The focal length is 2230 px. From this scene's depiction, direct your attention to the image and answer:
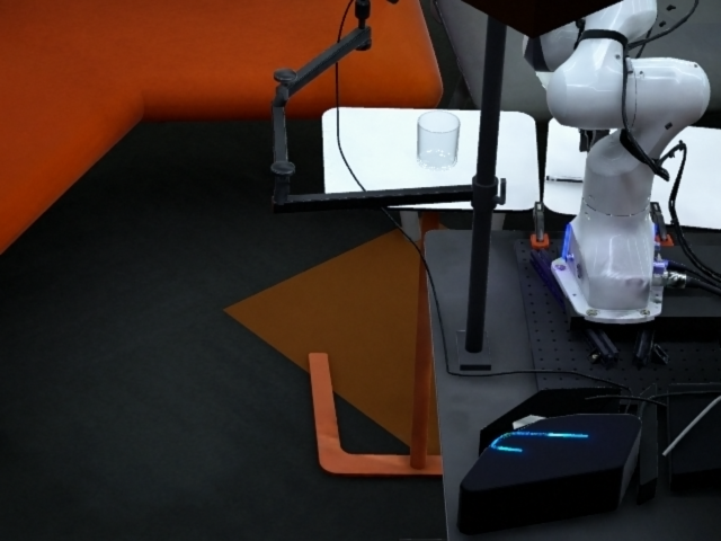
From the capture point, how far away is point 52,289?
4.975 meters

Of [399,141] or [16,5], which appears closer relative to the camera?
[399,141]

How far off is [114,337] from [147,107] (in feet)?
1.652

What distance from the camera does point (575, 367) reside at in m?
3.532

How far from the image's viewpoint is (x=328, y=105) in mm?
4872

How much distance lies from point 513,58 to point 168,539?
138.9 cm

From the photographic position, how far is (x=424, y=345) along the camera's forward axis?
4329 mm

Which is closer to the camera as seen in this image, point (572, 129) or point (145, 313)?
point (572, 129)

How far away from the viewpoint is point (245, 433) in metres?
4.573

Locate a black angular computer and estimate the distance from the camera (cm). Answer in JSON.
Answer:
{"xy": [497, 487], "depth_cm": 317.5}

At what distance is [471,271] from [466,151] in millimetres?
859

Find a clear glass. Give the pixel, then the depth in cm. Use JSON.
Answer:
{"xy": [444, 154], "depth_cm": 421.4}

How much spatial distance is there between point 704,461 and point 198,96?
1871 millimetres

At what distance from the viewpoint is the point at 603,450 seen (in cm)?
324.9

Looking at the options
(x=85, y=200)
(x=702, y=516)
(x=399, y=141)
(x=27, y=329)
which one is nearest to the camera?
(x=702, y=516)

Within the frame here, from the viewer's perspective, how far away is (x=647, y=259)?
11.714 ft

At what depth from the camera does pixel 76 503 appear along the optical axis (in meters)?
4.382

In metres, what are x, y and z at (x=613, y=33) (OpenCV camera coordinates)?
(0.391, -0.367, 3.450)

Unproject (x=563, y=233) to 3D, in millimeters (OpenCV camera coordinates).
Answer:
(353, -64, 3868)
